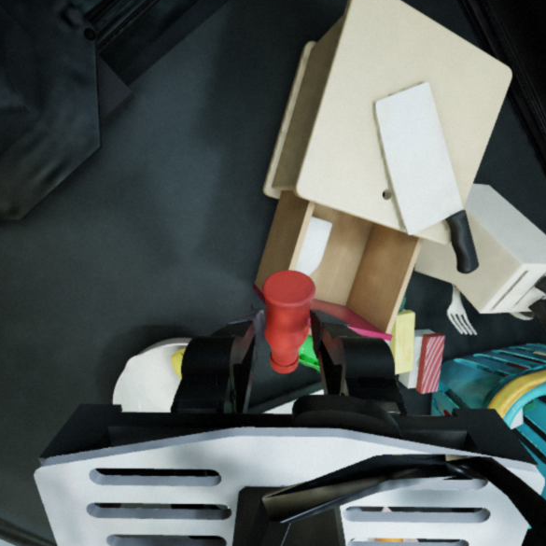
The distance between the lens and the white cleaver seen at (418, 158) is 10 inches.
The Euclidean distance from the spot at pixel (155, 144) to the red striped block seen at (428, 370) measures 16 inches.
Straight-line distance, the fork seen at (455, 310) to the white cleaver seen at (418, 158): 7 inches.
